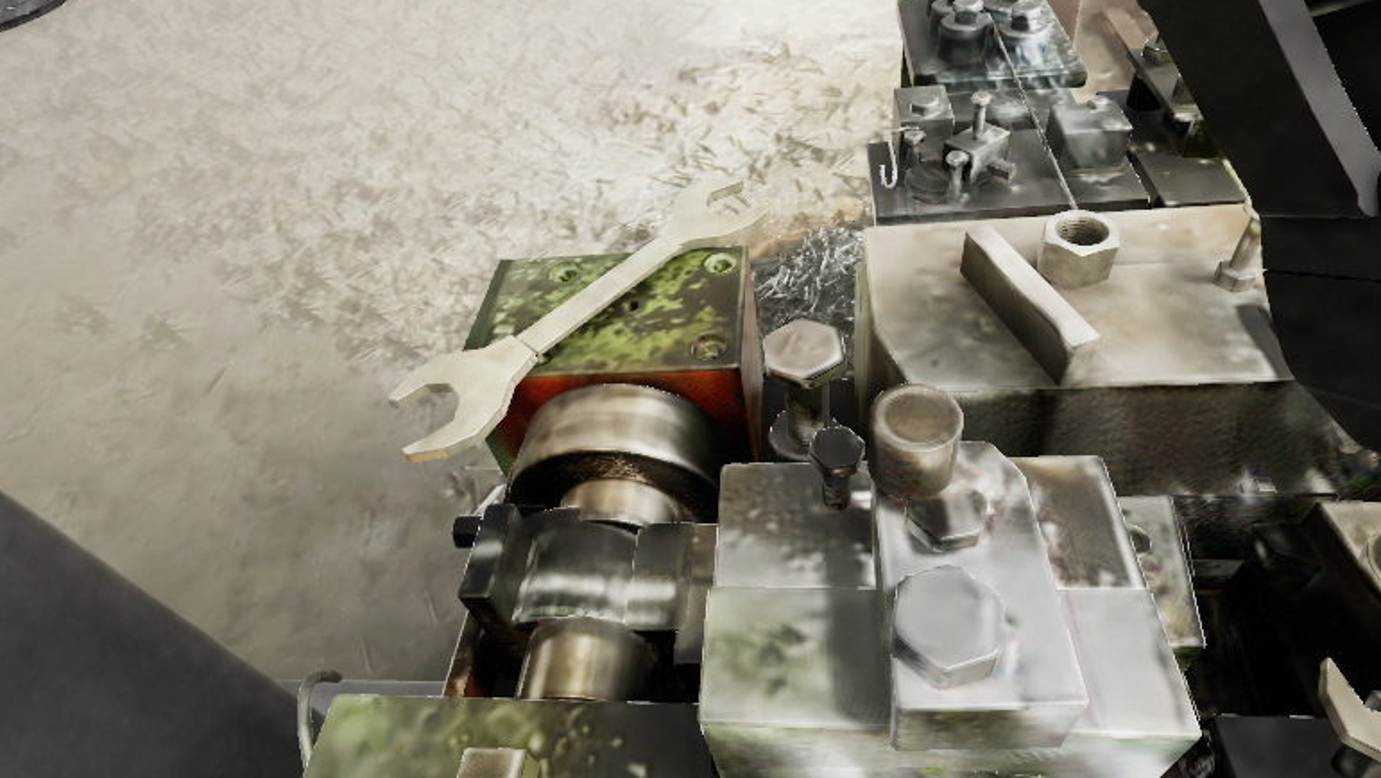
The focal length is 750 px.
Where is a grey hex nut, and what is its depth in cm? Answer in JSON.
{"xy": [1072, 259], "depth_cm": 28.6}
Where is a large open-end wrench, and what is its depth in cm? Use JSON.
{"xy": [471, 384], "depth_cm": 34.9}
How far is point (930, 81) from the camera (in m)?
0.655
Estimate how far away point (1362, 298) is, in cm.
13.6
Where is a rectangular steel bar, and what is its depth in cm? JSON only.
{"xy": [991, 273], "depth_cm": 28.3}
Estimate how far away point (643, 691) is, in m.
0.274
